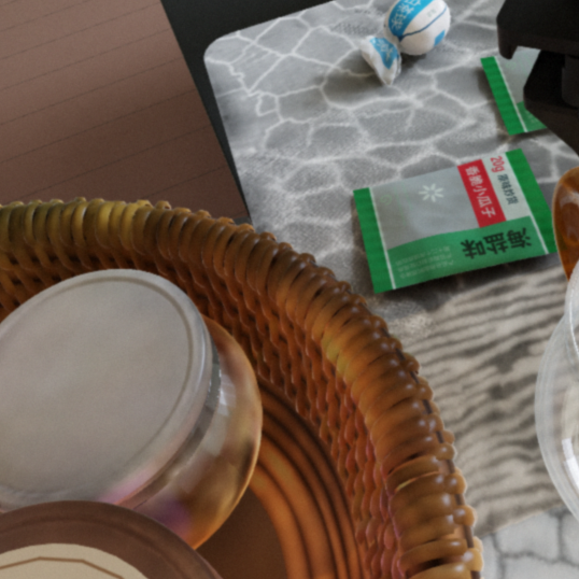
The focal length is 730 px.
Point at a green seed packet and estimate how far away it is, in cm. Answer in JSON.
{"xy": [409, 239], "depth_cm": 32.8}
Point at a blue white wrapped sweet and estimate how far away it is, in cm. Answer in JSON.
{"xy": [412, 15], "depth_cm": 40.2}
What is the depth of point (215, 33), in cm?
79.6
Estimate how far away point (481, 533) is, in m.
0.246
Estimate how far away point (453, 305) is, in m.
0.308
